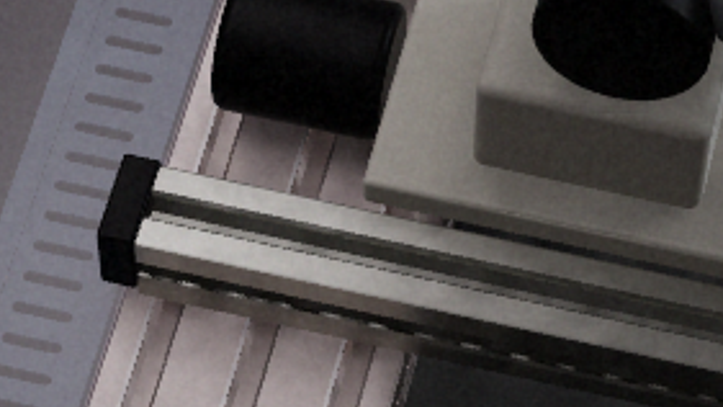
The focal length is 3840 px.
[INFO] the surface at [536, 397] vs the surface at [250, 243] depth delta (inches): 35.3
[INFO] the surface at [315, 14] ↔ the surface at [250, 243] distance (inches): 2.9
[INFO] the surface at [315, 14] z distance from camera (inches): 45.9
